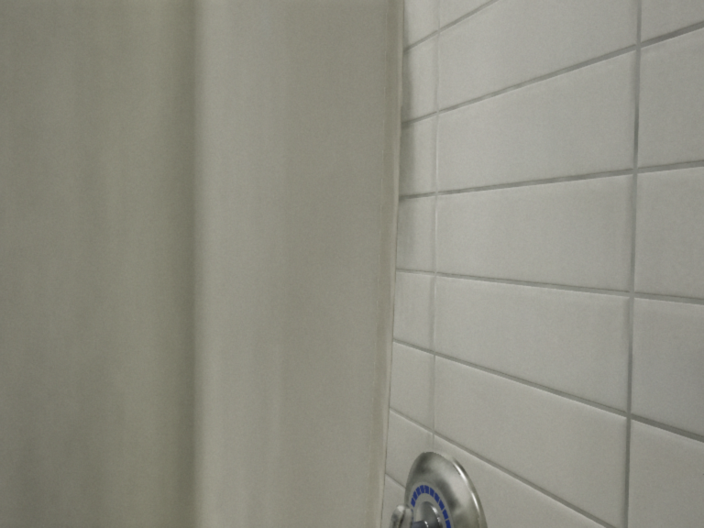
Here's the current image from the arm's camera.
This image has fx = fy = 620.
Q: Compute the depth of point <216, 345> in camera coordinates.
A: Point <216, 345> sits 26.1 centimeters from the camera.
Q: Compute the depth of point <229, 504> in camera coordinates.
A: Point <229, 504> sits 26.5 centimeters from the camera.
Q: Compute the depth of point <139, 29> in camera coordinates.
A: Point <139, 29> sits 20.8 centimeters from the camera.
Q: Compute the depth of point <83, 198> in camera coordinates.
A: Point <83, 198> sits 16.9 centimeters from the camera.
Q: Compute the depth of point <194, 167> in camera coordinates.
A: Point <194, 167> sits 25.3 centimeters from the camera.
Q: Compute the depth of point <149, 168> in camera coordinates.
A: Point <149, 168> sits 22.2 centimeters from the camera.
